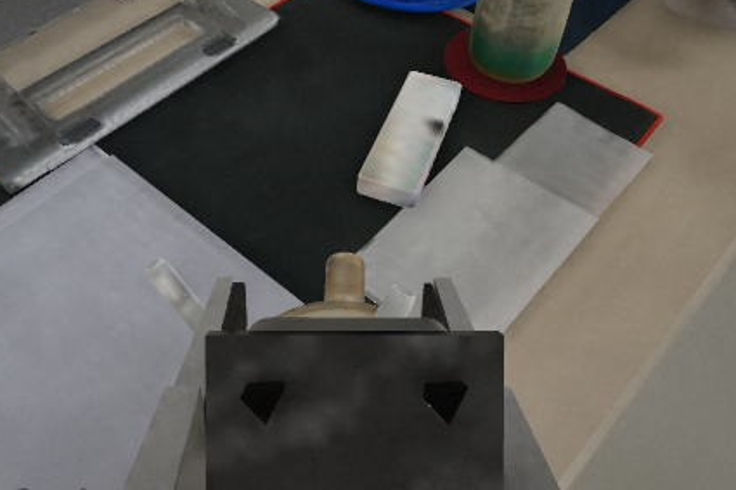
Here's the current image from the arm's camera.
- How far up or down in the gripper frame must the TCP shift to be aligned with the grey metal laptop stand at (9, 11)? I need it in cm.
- up: 3 cm
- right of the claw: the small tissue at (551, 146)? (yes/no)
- yes
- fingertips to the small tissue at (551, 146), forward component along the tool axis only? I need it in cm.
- 24 cm
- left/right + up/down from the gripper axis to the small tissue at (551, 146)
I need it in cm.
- right: 14 cm and down: 4 cm
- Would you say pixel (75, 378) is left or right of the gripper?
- left
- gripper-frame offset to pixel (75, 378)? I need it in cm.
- left: 12 cm, down: 11 cm and forward: 10 cm
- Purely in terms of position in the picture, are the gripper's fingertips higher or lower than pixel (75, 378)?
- higher
